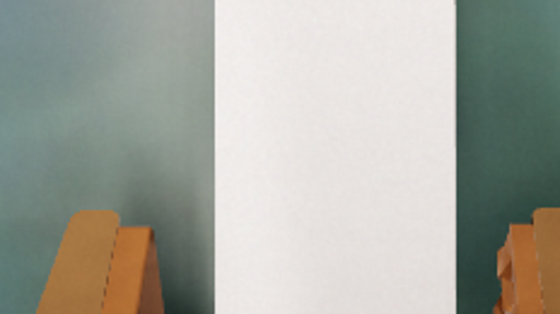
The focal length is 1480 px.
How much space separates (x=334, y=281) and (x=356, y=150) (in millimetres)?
13

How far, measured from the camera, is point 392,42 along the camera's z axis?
0.15m

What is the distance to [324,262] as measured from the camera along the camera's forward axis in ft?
0.48

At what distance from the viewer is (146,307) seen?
128mm

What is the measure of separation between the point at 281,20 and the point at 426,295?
31 mm

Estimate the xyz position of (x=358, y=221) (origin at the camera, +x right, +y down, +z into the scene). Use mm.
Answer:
(8, 6, 148)

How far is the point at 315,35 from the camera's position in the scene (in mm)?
149

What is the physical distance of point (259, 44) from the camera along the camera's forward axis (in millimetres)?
149

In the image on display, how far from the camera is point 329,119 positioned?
0.15 metres

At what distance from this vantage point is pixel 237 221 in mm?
149

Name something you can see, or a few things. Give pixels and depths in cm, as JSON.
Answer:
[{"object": "white label", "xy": [375, 175], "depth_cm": 14.8}]

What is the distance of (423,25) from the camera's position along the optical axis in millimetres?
148

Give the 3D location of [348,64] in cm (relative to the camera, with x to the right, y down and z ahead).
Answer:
(0.7, -0.9, 14.9)
